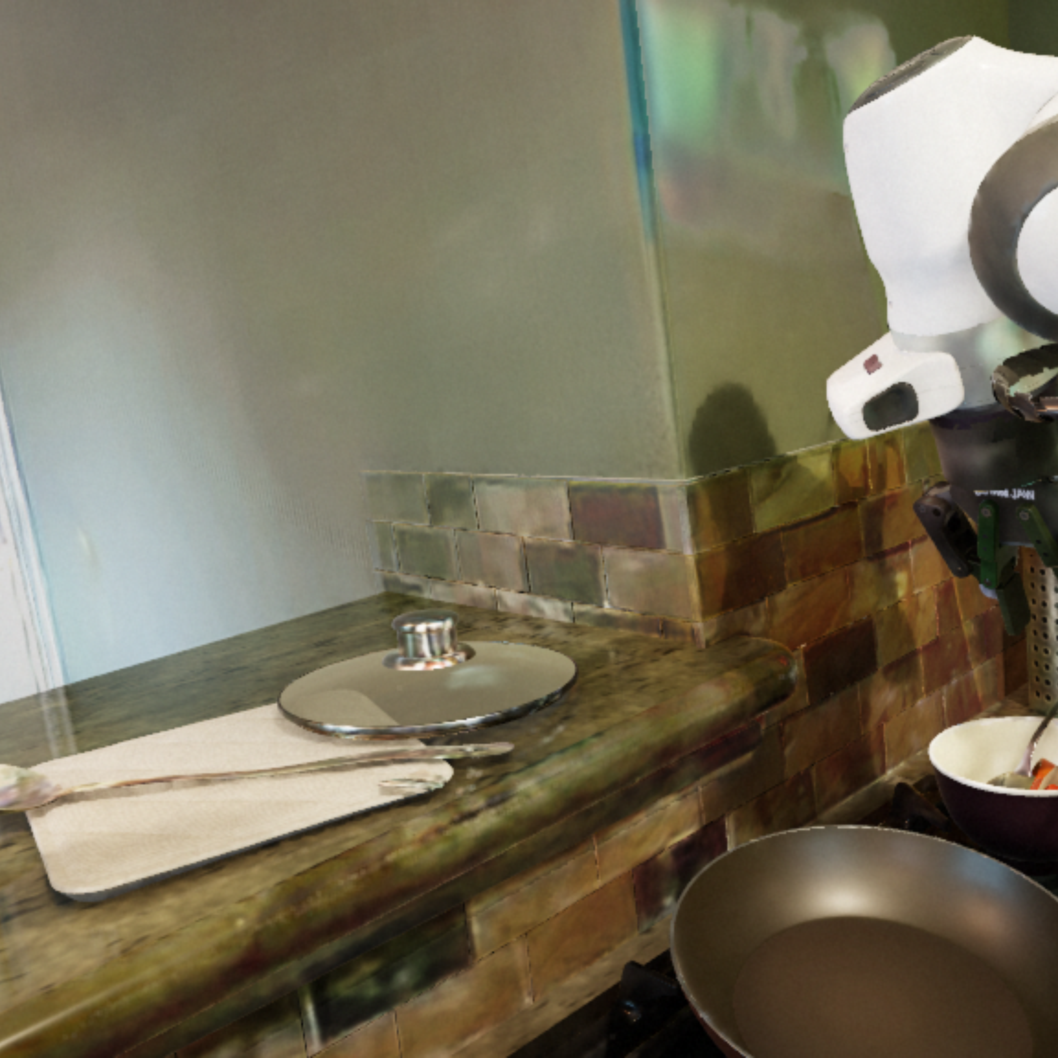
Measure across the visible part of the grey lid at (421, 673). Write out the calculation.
Real size ≈ 18.7 cm
Edge pixels: (286, 686), (573, 660)
Size in the image = sqrt((573 - 286)^2 + (686 - 660)^2) = 288 px
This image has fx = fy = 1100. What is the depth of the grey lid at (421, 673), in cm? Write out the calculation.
Depth = focal length * real size / size in the image = 1100 * 18.7 / 288 = 71.4 cm
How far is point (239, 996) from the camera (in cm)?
52.5
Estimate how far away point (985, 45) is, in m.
0.538
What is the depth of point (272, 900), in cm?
48.5
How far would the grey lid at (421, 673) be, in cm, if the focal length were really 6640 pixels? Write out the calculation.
Depth = focal length * real size / size in the image = 6640 * 18.7 / 288 = 431.1 cm
